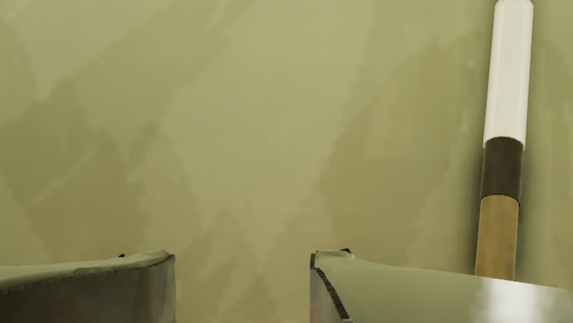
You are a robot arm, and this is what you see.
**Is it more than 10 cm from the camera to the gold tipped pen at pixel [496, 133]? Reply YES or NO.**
YES

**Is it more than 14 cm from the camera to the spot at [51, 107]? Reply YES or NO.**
YES

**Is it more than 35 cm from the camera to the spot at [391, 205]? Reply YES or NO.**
NO

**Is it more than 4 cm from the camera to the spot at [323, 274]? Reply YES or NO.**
YES

